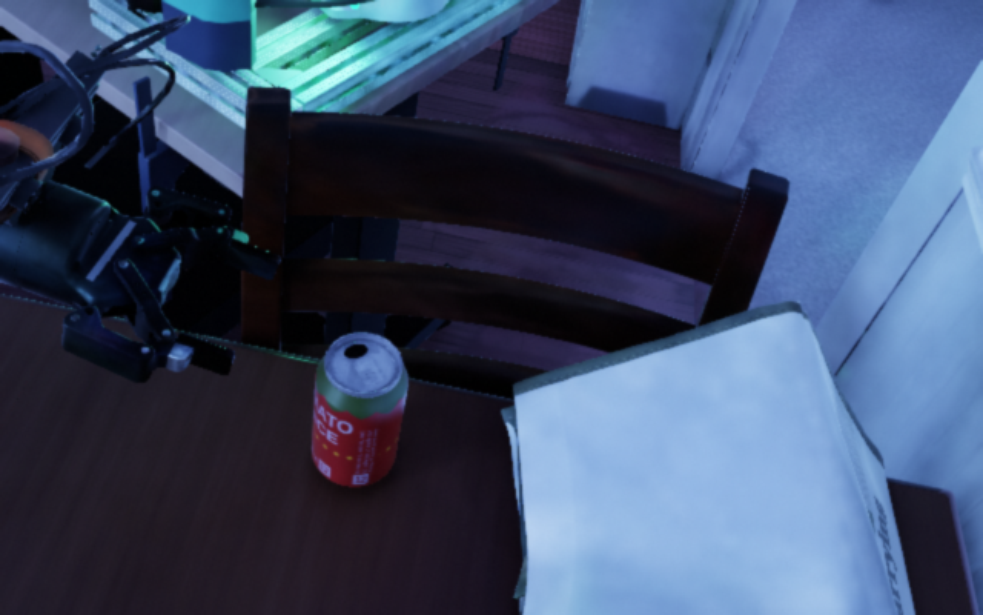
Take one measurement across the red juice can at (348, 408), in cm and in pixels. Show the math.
Actual size ≈ 6.4 cm
Endpoints: (313, 407), (403, 412)
Apparent size = √((403 - 313)² + (412 - 407)²) = 90 px
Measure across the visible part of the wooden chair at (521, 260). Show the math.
Actual size ≈ 42.1 cm
Endpoints: (242, 213), (750, 300)
Apparent size = √((750 - 242)² + (300 - 213)²) = 515 px
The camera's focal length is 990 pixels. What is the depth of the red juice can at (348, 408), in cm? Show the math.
Distance = focal length × actual size / apparent size = 990 × 6.4 / 90 = 70.4 cm
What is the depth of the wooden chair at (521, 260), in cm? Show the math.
Distance = focal length × actual size / apparent size = 990 × 42.1 / 515 = 80.9 cm
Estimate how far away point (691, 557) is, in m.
0.654
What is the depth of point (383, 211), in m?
0.820
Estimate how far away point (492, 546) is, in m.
0.758
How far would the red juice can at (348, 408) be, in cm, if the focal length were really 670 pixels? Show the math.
Distance = focal length × actual size / apparent size = 670 × 6.4 / 90 = 47.6 cm
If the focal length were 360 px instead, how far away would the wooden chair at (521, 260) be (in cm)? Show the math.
Distance = focal length × actual size / apparent size = 360 × 42.1 / 515 = 29.4 cm
